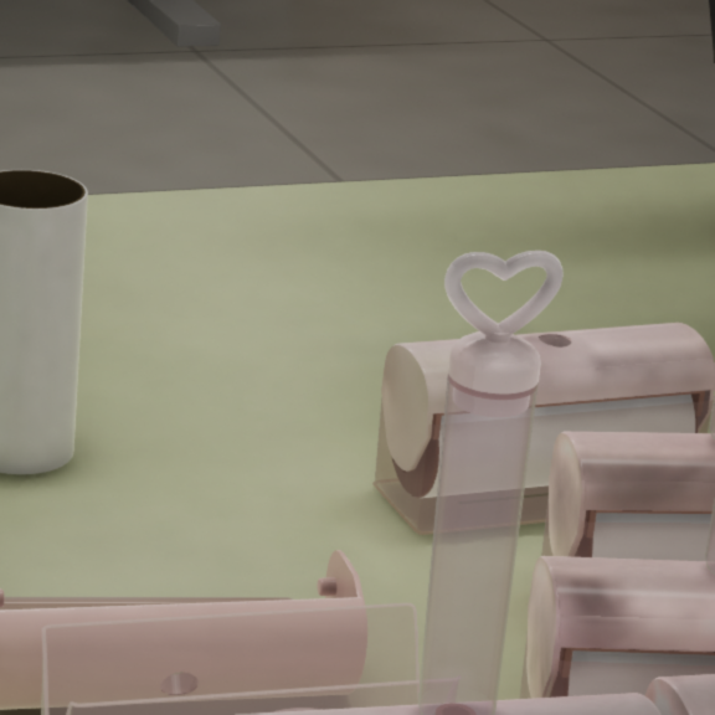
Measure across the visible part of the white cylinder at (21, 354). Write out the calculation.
Physical size: about 10.8 cm
Edges: (17, 473), (29, 170)
Apparent size = sqrt((29 - 17)^2 + (473 - 170)^2) = 303 px
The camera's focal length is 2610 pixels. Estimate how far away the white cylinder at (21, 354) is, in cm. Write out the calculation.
Distance = focal length * physical size / apparent size = 2610 * 10.8 / 303 = 93.0 cm
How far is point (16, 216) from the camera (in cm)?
88.7
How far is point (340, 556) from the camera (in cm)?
80.0
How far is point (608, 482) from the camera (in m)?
0.828
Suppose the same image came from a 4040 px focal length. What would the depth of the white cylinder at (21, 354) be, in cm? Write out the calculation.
Distance = focal length * physical size / apparent size = 4040 * 10.8 / 303 = 144.0 cm
